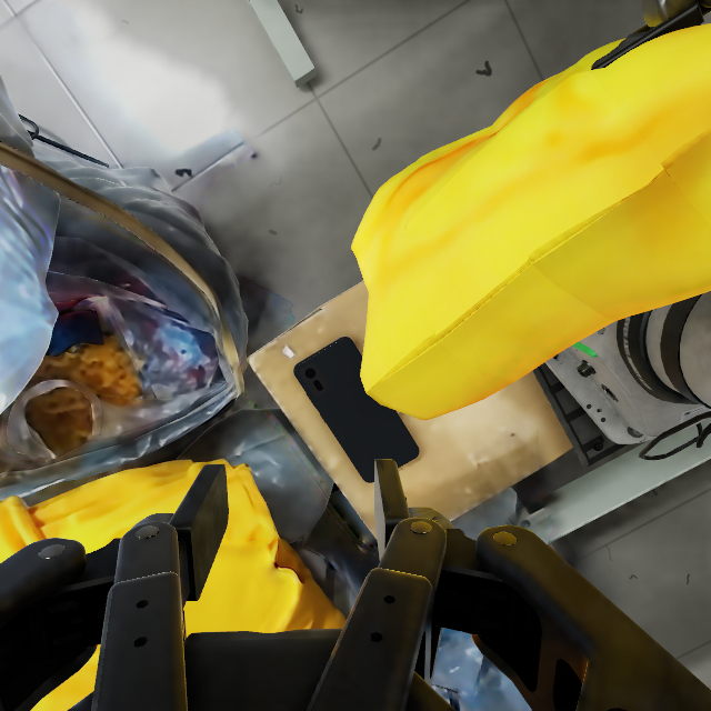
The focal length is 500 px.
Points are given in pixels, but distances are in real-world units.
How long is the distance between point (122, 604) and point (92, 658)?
1.918 feet

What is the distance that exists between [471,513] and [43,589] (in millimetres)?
934

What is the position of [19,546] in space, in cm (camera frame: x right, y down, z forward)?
(-35.7, 20.2, 53.3)

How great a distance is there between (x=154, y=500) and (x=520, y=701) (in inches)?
37.53

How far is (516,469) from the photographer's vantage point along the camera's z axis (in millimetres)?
613

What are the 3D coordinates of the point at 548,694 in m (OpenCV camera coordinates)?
(0.036, 0.063, 0.093)

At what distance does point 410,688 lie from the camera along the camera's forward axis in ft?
0.256

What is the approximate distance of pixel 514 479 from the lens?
0.616 meters

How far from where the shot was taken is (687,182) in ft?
0.464

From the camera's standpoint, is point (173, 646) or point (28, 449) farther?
point (28, 449)

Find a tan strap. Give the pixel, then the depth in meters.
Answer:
(159,244), 0.630 meters

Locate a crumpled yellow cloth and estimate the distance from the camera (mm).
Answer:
(458,241), 192 mm

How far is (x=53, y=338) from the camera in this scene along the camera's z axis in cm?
60.3

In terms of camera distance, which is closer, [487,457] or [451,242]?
[451,242]

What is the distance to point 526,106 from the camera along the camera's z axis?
0.237m

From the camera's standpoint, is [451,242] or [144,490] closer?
[451,242]

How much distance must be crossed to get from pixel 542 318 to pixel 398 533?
10.7cm

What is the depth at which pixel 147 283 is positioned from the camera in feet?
2.045

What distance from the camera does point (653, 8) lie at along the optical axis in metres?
0.173
